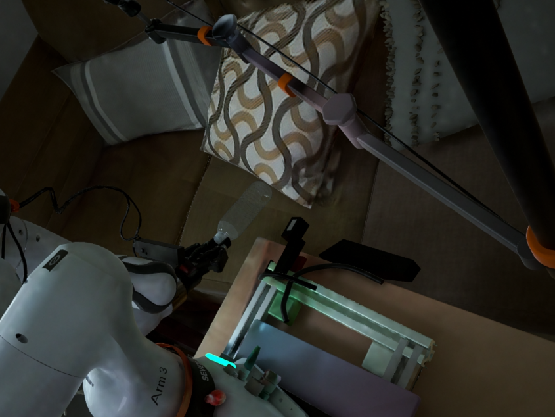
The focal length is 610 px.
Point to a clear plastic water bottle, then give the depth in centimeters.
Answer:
(236, 224), 144.2 centimeters

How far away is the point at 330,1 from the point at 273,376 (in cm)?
93.6

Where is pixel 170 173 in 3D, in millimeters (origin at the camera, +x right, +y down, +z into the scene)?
(-316, -102, 1812)

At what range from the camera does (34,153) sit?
80.90 inches

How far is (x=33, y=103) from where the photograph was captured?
79.57 inches

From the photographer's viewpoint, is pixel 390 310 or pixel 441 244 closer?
pixel 390 310

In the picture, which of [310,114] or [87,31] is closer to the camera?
[310,114]

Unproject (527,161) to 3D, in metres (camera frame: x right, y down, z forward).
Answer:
(0.166, -0.031, 0.411)

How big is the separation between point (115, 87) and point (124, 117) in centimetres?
10.2

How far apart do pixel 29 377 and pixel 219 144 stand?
1061mm

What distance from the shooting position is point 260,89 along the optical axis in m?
1.50

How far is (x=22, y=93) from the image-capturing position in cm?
201.6

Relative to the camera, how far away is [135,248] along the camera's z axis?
1.35 meters

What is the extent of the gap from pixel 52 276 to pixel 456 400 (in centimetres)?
52.2

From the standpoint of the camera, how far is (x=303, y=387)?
2.879ft

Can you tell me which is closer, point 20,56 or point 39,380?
point 39,380

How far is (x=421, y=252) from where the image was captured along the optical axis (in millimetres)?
1273

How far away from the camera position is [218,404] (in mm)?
791
